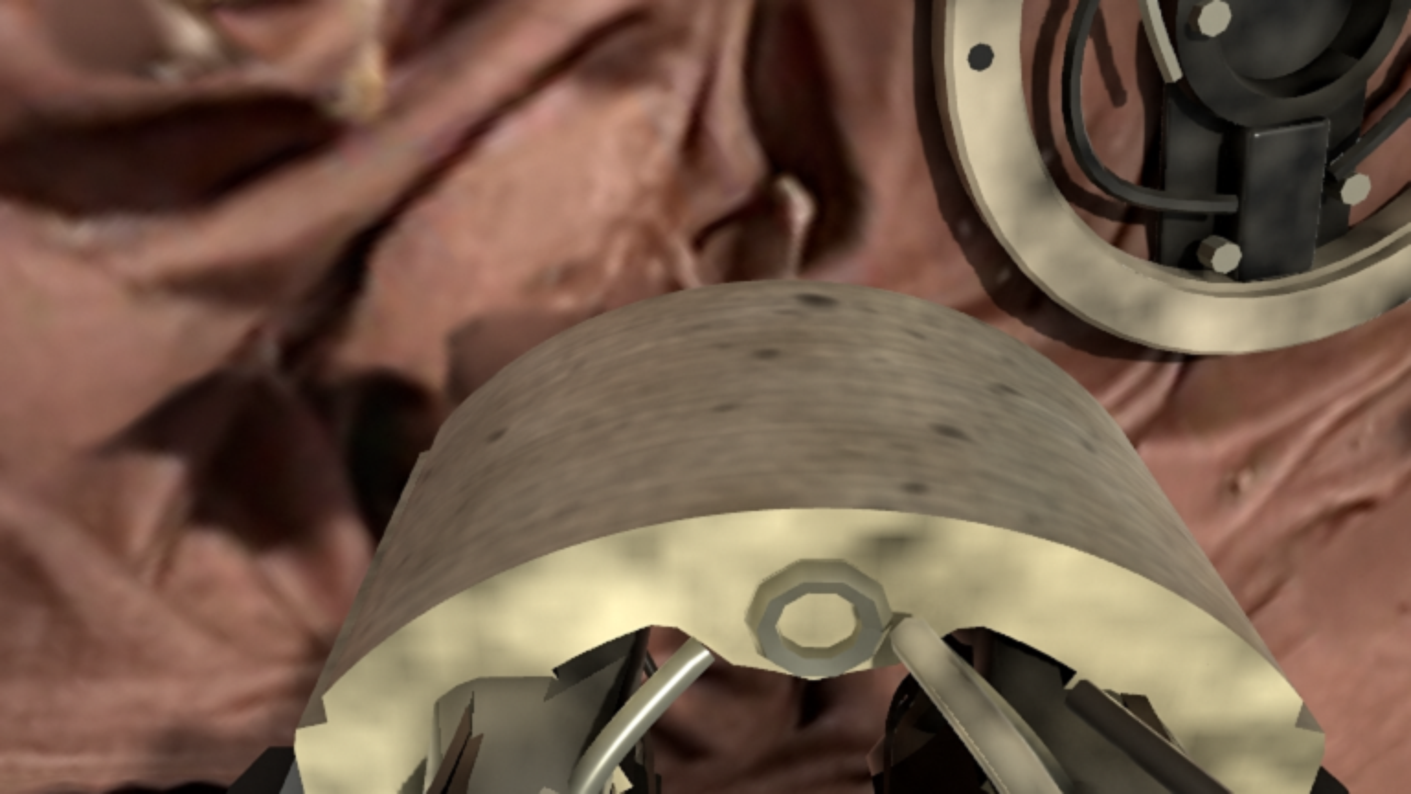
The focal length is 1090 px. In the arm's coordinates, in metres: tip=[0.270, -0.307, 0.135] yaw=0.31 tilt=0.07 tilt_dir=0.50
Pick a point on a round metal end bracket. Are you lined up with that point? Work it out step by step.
Round metal end bracket: at (1228, 107)
Going straight down, the gripper lands at: (719, 392)
Error right in the image: about 0.078 m
Error up in the image: about 0.047 m
Image right, in the arm's axes = (cos(yaw), sin(yaw)) = (cos(0.31), sin(0.31)) = (0.952, 0.305)
Image up, in the arm's axes = (-sin(yaw), cos(yaw)) = (-0.305, 0.952)
Move = error right * image right + error up * image up = 0.078 * (0.952, 0.305) + 0.047 * (-0.305, 0.952) = (0.060, 0.069) m
New position = tip + move = (0.270, -0.307) + (0.060, 0.069) = (0.330, -0.238) m
Distance to move = sqrt(0.060^2 + 0.069^2) = 0.091 m
Lined up (within 0.02 m)? 0.091 >= 0.02, so no
